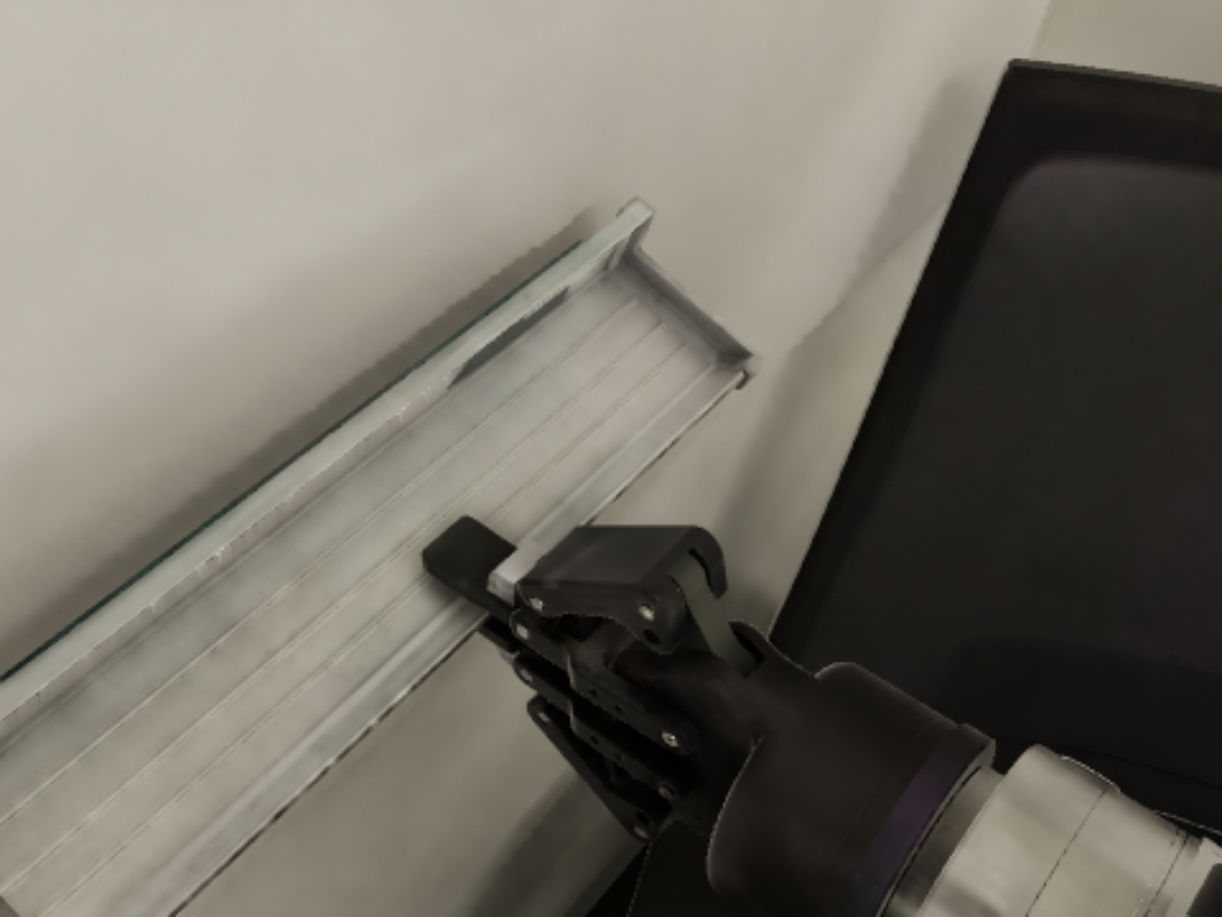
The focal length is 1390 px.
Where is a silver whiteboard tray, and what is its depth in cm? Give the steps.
Location: (339, 589)
Opposite edges: (244, 493), (401, 702)
Span in pixels = √((401 - 244)² + (702 - 493)²) = 261 px
True span ≈ 7.4 cm
Depth = focal length × true span / span in pixels = 1390 × 7.4 / 261 = 39.4 cm
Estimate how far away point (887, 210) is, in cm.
85.0
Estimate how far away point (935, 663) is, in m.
1.000
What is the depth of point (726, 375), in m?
0.499
